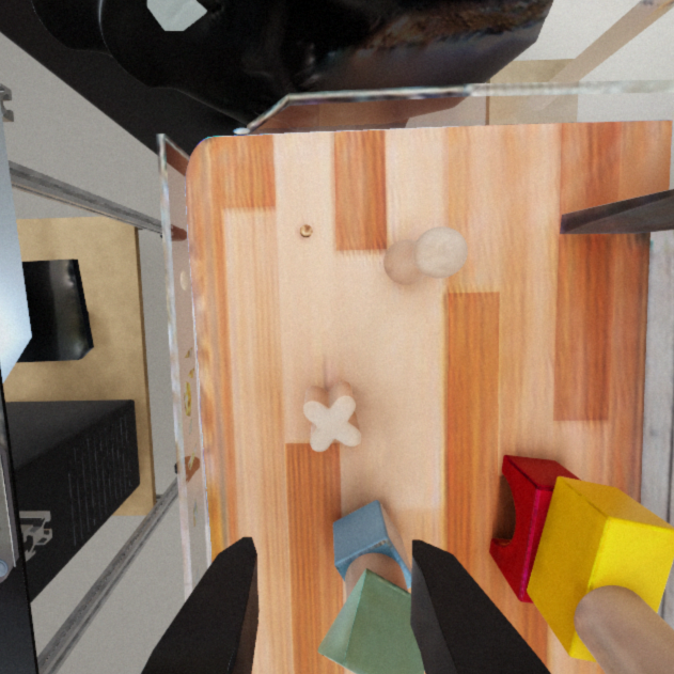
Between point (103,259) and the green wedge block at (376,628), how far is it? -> 61.7cm
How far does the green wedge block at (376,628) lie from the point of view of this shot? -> 12.6cm
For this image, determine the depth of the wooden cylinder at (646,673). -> 11.7cm
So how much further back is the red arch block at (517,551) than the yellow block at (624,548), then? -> 3.9cm
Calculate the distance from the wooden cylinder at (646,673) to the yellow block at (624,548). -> 3.5cm
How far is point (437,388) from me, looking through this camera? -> 18.7cm
